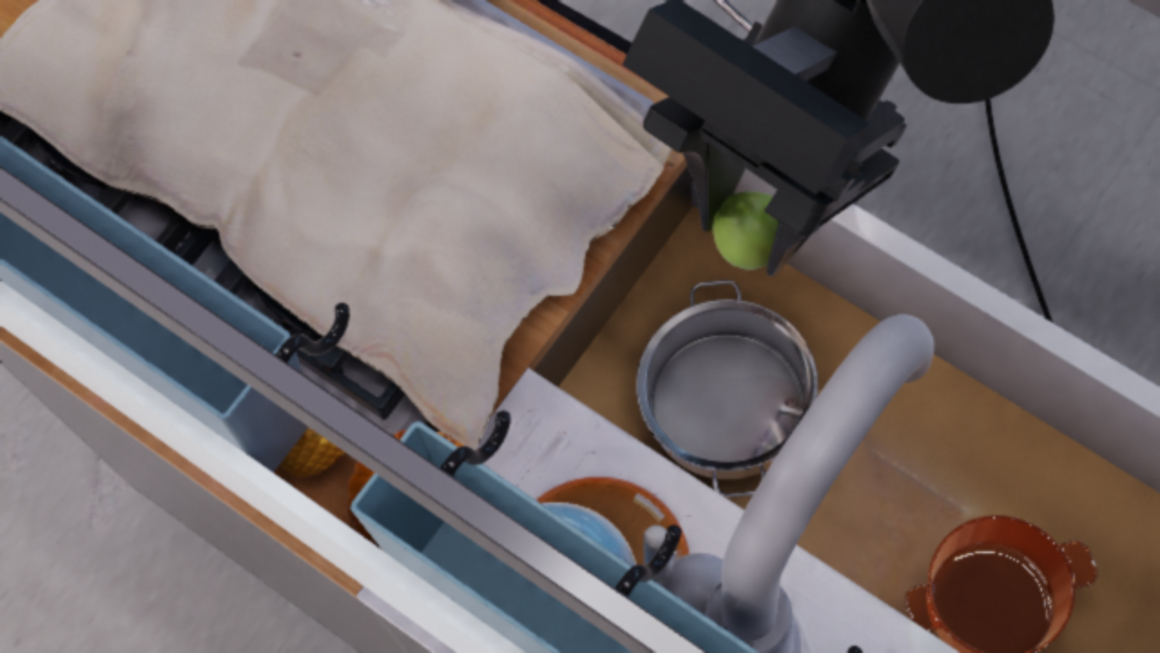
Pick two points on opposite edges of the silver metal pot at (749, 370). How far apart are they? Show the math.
Physical span ≈ 9.5 cm
Edges: (672, 457), (775, 313)
Span in pixels = √((775 − 672)² + (457 − 313)²) = 177 px
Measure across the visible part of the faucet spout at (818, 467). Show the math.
Physical span ≈ 14.8 cm
Edges: (724, 623), (910, 315)
Span in pixels = √((910 − 724)² + (623 − 315)²) = 360 px
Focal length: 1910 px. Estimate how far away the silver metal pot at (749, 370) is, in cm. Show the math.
Distance = focal length × physical span ÷ span in pixels = 1910 × 9.5 ÷ 177 = 102.5 cm
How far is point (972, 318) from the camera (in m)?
0.95
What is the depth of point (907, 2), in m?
0.68
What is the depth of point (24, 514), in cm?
148.5
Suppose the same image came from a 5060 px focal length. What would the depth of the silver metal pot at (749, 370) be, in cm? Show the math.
Distance = focal length × physical span ÷ span in pixels = 5060 × 9.5 ÷ 177 = 271.6 cm
